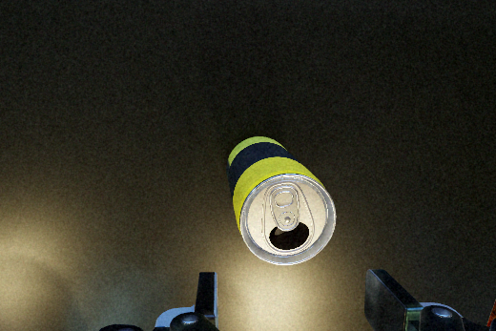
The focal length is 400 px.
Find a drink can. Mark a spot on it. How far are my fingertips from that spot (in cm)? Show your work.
Where the fingertips would meet: pixel (289, 286), depth ≈ 17.1 cm
Drink can: pixel (278, 207), depth ≈ 22.2 cm
Forward = object depth − fingertip depth = 22.2 − 17.1 = 5.1 cm
Right of the fingertips ≈ 0.0 cm
Down from the fingertips ≈ -3.5 cm
Straight-line distance = √(forward² + right² + down²) = √(5.1² + 0.0² + (-3.5)²) = 6.2 cm
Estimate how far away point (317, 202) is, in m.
0.224
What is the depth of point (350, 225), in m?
0.378
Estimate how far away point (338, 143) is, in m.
0.351
